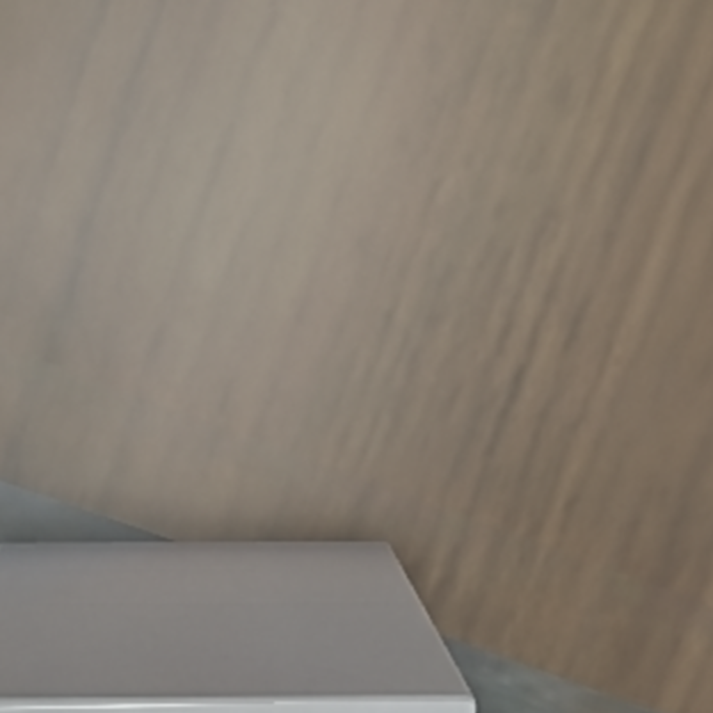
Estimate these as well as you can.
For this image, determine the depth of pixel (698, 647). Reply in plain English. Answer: Somewhere near 21.3 centimeters.
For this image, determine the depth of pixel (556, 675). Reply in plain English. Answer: Somewhere near 21.0 centimeters.
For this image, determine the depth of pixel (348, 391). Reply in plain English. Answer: Somewhere near 20.0 centimeters.
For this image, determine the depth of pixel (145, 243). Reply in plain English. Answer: Somewhere near 19.3 centimeters.
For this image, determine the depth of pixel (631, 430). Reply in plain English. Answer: Somewhere near 20.7 centimeters.
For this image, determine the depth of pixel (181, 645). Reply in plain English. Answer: Somewhere near 15.1 centimeters.
